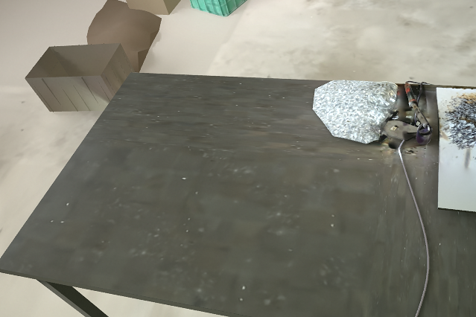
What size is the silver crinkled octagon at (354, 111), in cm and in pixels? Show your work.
True size ≈ 26.4 cm
Edge pixels: (313, 110), (390, 113)
Size in pixels = sqrt((390 - 313)^2 + (113 - 110)^2) = 77 px
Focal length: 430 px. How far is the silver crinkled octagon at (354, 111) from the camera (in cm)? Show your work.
Distance = focal length * true size / size in pixels = 430 * 26.4 / 77 = 147.4 cm
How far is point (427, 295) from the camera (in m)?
1.068
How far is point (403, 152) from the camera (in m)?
1.368
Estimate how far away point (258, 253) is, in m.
1.209
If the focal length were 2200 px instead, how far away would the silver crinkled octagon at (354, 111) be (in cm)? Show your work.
Distance = focal length * true size / size in pixels = 2200 * 26.4 / 77 = 754.3 cm
